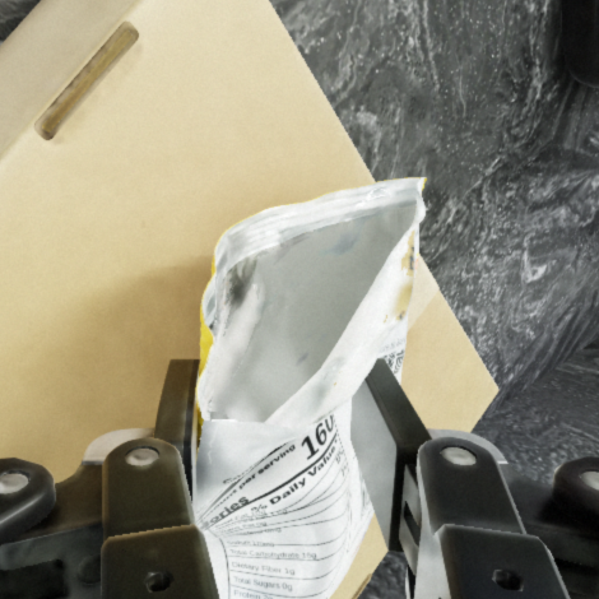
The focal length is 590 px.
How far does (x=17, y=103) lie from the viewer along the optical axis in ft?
0.50

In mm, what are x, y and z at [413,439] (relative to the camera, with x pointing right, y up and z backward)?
(19, -23, -104)

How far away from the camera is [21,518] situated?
78mm

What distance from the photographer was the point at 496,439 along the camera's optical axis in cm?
56.5

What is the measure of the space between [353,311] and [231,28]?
0.310 ft

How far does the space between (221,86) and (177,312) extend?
0.241 feet

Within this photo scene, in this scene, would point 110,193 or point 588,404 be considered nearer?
point 110,193

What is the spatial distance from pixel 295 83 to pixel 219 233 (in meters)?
0.06

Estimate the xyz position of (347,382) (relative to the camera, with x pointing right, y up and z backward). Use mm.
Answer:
(9, -17, -122)

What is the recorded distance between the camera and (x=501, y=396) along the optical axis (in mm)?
596

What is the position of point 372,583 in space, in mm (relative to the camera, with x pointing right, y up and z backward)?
(50, -199, -437)

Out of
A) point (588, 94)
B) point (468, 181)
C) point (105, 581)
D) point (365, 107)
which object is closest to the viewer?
point (105, 581)

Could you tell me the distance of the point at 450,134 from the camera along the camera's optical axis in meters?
0.39

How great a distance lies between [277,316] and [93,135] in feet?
0.24

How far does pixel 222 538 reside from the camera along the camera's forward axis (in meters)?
0.16

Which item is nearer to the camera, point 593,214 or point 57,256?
point 57,256

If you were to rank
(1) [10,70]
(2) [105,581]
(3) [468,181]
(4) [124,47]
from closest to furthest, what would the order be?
1. (2) [105,581]
2. (4) [124,47]
3. (1) [10,70]
4. (3) [468,181]

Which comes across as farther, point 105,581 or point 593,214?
point 593,214

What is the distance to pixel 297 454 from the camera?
15.0 cm

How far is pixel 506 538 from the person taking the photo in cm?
7.2

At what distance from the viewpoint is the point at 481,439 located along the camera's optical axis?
11.1 cm

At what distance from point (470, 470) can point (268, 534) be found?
81mm

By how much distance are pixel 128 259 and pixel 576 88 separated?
0.43 metres
